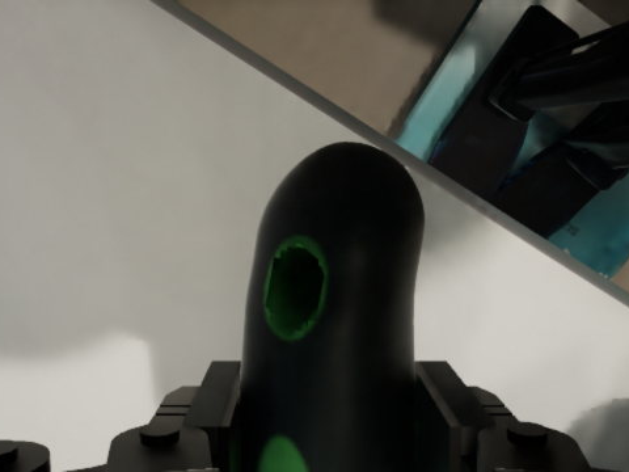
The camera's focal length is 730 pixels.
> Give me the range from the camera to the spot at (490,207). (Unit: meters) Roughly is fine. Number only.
0.20
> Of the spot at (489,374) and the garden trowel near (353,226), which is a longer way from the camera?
spot at (489,374)
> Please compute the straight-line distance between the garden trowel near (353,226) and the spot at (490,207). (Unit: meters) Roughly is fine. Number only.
0.11
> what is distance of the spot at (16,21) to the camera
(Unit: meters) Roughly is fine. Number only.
0.17
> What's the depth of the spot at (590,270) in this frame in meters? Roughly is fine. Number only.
0.21
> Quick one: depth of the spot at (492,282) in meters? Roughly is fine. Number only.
0.19
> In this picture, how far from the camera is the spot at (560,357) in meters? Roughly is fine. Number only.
0.19
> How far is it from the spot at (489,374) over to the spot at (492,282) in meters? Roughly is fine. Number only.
0.03
